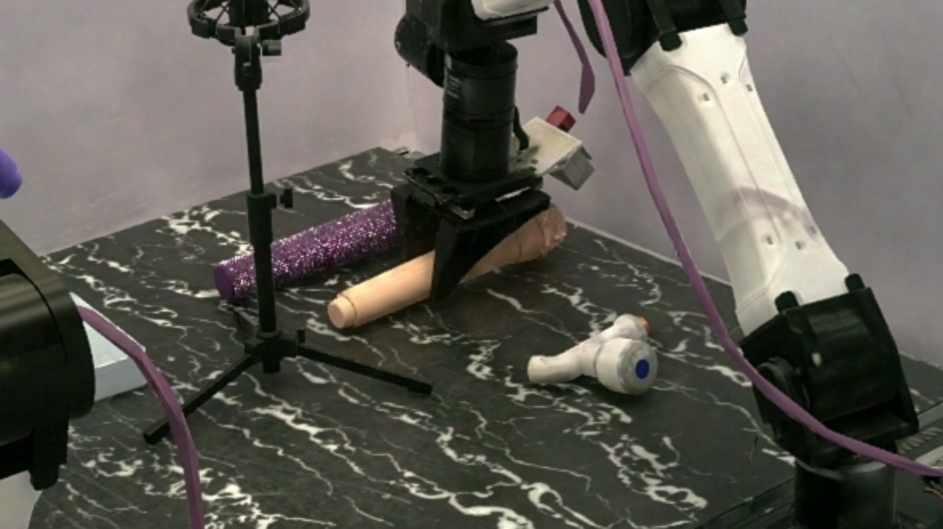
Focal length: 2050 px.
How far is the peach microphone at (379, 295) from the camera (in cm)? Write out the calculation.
True span ≈ 9.2 cm
Opposite edges: (330, 318), (431, 273)
Span in pixels = √((431 - 330)² + (318 - 273)²) = 111 px
Depth = focal length × true span / span in pixels = 2050 × 9.2 / 111 = 169.9 cm
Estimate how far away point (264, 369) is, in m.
1.551
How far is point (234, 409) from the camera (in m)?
1.524
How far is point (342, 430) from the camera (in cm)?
148.3
